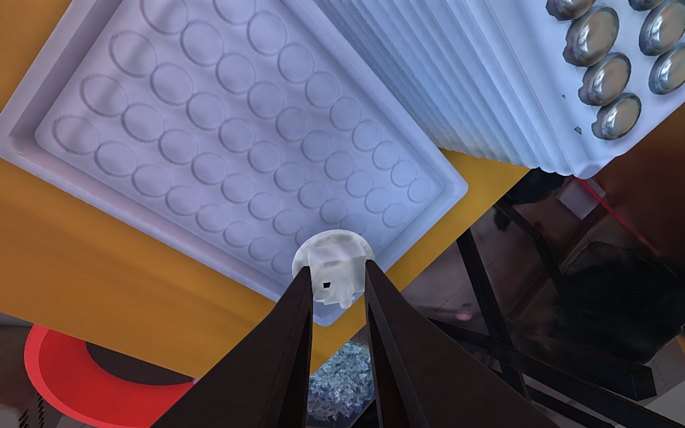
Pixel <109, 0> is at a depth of 85 mm.
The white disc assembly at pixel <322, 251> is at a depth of 108 mm.
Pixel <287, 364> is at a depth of 66 mm.
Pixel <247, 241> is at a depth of 132 mm.
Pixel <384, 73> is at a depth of 116 mm.
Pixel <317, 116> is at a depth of 116 mm.
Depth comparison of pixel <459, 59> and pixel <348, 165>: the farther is pixel <348, 165>.
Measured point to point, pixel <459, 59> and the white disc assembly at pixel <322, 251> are 72 mm apart.
